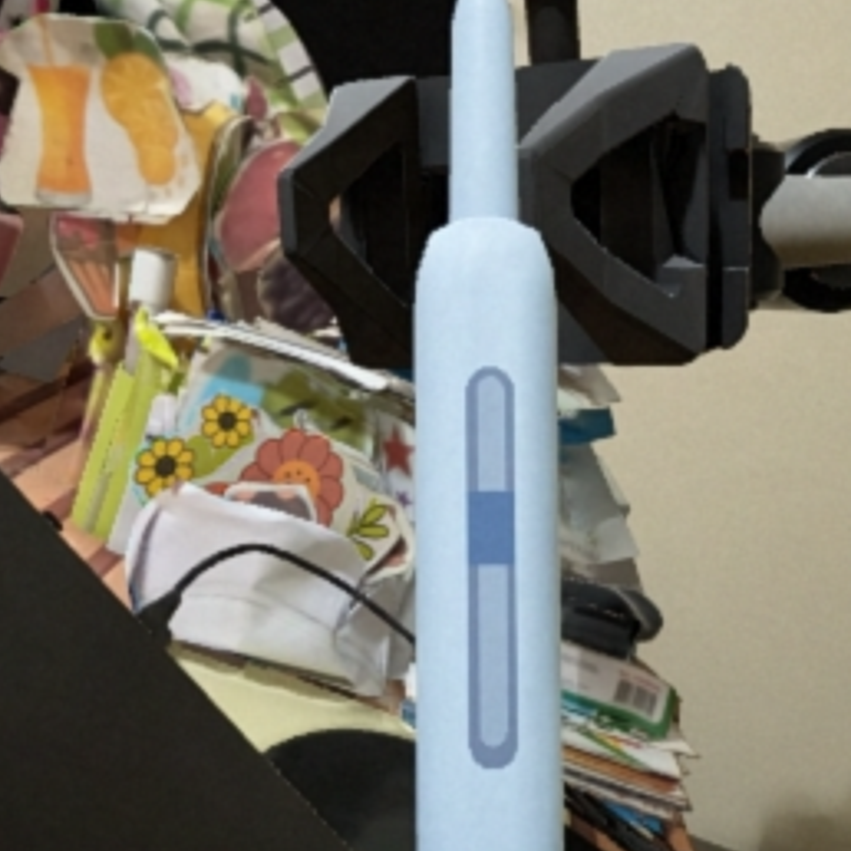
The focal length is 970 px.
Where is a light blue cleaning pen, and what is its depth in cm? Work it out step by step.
Pixel: (466, 836)
Edges: (415, 588), (559, 588)
Span in pixels = 559 − 415 = 144 px
Real span ≈ 1.2 cm
Distance from the camera = focal length × real span ÷ span in pixels = 970 × 1.2 ÷ 144 = 8.1 cm
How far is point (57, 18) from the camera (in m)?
0.447
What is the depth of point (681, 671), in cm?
84.5
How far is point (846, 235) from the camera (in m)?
0.319
